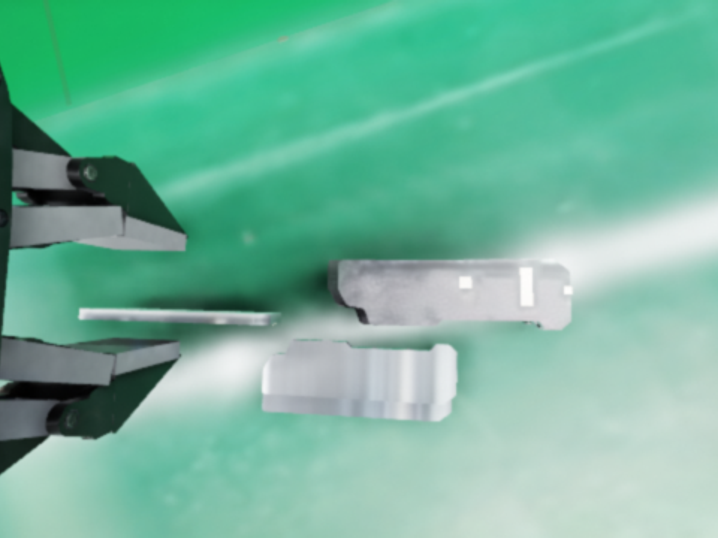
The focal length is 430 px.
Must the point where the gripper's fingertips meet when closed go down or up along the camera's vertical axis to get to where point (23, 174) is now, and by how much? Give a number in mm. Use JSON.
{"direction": "up", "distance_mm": 30}

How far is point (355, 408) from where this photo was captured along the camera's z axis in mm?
158

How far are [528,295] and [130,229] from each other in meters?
0.12

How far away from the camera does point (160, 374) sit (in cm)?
14.3

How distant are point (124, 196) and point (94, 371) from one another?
49 millimetres

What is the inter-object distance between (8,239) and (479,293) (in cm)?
11.3

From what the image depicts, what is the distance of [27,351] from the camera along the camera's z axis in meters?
0.09

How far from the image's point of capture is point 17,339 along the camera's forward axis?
0.09 meters

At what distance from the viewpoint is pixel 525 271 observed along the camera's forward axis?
130 millimetres

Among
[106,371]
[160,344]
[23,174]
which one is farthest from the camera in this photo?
[160,344]

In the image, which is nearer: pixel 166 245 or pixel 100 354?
pixel 100 354

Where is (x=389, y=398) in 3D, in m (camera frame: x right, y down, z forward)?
(0.011, 0.046, 0.153)

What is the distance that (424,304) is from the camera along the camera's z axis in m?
0.13

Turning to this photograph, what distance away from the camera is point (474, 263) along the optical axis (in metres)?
0.13

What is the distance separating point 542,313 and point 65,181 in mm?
134

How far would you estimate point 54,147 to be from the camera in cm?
10.3

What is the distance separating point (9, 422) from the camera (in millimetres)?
91

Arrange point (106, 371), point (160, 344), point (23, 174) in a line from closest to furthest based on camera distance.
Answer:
point (23, 174)
point (106, 371)
point (160, 344)

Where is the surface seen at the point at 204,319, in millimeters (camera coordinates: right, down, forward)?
(-54, 17, 149)

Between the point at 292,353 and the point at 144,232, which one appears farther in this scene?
the point at 292,353

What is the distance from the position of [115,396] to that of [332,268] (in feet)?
0.24

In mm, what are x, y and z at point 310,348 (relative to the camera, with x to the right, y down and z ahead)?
(-17, 29, 157)

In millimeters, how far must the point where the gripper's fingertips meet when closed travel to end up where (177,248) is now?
22

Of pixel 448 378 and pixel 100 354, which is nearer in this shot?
pixel 100 354

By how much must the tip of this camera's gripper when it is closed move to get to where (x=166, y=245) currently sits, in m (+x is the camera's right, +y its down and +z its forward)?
(0.013, -0.017, -0.013)

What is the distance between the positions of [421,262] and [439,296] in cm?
1.2
